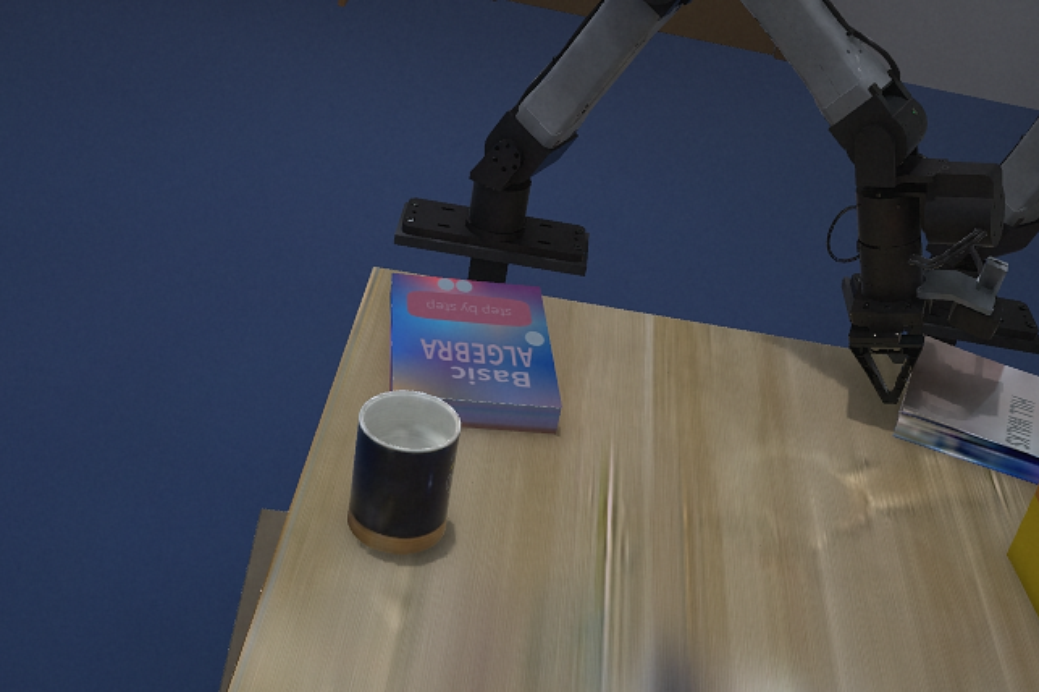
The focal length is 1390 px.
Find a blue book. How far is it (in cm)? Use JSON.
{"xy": [461, 338], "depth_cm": 130.3}
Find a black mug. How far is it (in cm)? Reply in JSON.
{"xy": [420, 482], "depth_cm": 104.9}
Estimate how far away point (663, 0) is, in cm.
126.7
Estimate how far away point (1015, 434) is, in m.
1.308
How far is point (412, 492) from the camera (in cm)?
105.3
